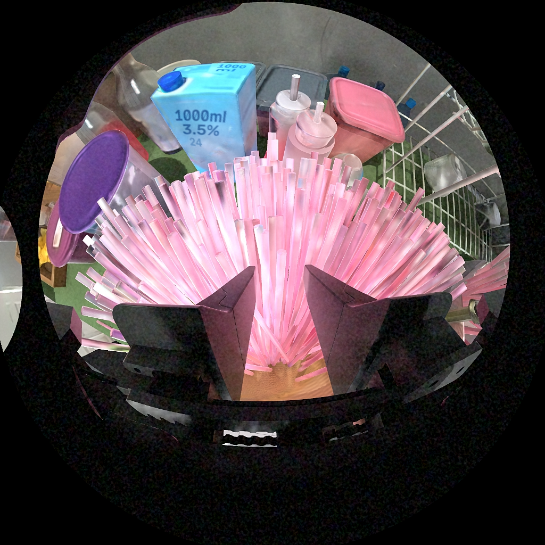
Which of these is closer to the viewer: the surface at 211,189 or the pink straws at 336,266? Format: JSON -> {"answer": "surface at 211,189"}
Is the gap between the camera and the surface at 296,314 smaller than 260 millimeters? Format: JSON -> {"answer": true}
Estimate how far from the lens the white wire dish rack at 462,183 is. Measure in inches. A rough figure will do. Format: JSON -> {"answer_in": 4}
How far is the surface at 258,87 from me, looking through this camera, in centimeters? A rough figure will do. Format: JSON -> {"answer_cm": 21}
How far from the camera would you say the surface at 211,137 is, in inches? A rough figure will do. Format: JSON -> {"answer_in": 7}
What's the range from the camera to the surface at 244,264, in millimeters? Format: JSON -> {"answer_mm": 152}
